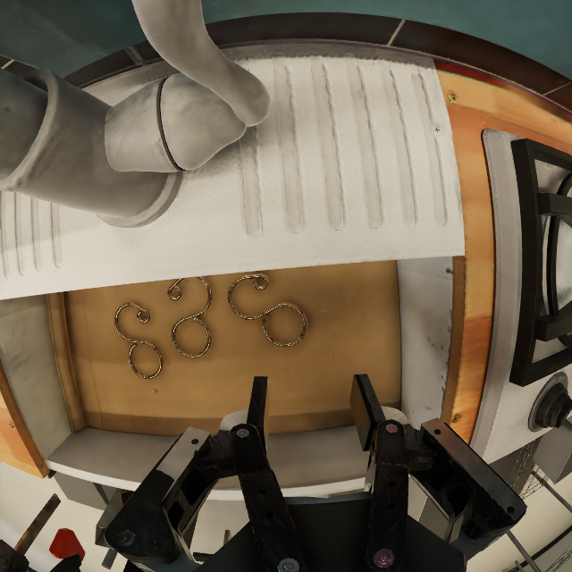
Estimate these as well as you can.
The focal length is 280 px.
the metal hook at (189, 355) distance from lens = 0.218 m
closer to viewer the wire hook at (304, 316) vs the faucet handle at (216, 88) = the faucet handle
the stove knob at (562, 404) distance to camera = 0.112 m
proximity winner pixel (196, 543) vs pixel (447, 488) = pixel (447, 488)
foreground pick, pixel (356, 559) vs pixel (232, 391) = pixel (356, 559)
